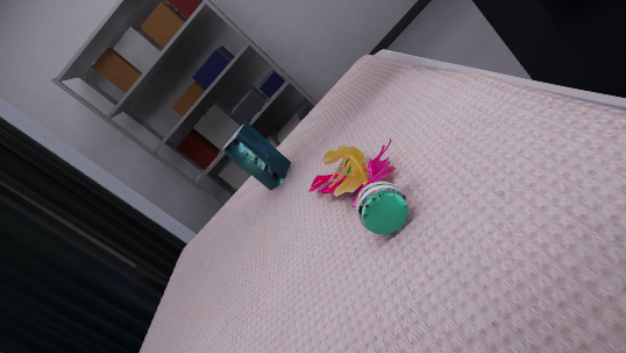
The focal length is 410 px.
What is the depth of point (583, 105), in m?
0.268
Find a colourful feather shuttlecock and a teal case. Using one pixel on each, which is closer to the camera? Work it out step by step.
Colourful feather shuttlecock: pixel (377, 202), depth ≈ 31.8 cm
Teal case: pixel (253, 157), depth ≈ 66.2 cm
Compare the depths: 31.8 < 66.2
Answer: colourful feather shuttlecock
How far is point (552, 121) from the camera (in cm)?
28.0
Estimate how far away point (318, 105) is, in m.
0.870
